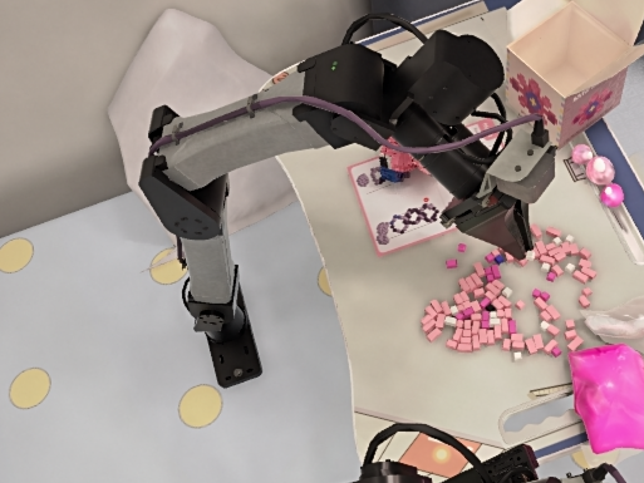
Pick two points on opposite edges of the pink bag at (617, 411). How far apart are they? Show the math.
Physical span: about 11.8 cm
Edges: (597, 347), (632, 455)
Span in pixels = sqrt((632 - 597)^2 + (455 - 347)^2) = 114 px
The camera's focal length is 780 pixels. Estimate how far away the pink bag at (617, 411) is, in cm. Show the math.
Depth = focal length * physical span / span in pixels = 780 * 11.8 / 114 = 80.7 cm
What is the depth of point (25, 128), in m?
1.207
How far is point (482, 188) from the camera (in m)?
0.719
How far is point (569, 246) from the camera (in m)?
0.894
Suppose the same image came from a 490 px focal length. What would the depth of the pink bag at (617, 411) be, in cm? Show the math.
Depth = focal length * physical span / span in pixels = 490 * 11.8 / 114 = 50.7 cm
